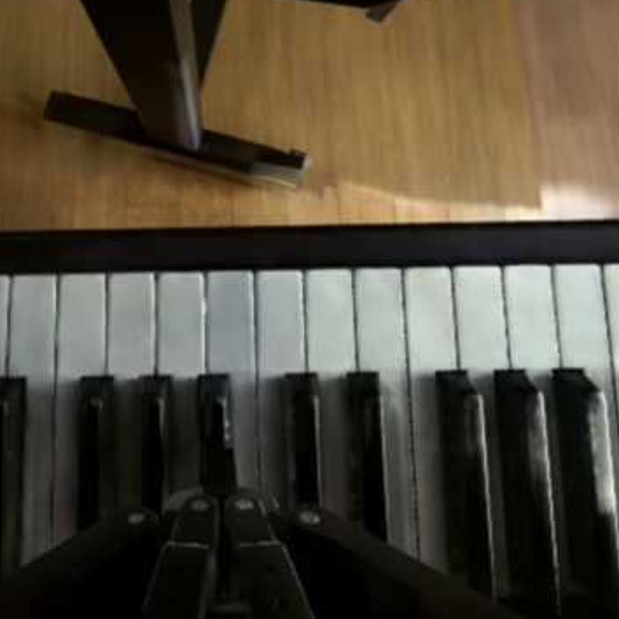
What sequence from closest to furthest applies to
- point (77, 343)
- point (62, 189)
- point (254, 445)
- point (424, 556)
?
point (77, 343) < point (254, 445) < point (424, 556) < point (62, 189)

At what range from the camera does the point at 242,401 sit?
183 mm

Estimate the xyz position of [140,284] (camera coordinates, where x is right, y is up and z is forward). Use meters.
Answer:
(-0.082, 0.014, 0.162)

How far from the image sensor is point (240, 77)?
0.857m

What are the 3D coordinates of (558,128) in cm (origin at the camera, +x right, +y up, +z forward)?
(62.2, 50.7, 108.5)

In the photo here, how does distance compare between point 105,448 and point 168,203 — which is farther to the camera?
point 168,203

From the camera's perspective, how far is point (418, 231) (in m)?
0.215

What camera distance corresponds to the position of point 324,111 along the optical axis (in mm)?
924

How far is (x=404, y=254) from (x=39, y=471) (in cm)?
21.0

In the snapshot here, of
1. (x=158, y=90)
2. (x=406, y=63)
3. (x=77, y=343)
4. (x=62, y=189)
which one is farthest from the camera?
(x=406, y=63)

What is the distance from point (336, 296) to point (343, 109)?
3.031ft

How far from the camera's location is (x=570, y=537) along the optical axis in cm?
23.0

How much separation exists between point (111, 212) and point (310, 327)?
2.758 feet

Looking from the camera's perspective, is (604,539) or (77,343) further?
(604,539)

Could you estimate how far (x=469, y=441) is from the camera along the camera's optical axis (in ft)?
0.651

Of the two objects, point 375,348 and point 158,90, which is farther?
point 158,90

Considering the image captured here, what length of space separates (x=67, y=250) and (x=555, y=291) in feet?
0.798

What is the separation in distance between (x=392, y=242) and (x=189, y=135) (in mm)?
602

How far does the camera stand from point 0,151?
71.4 centimetres

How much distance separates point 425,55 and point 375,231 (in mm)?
1050

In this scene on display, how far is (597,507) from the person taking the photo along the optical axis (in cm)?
21.7

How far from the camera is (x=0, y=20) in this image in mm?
666

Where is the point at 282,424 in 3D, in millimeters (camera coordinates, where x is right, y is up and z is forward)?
(-18, -48, 189)
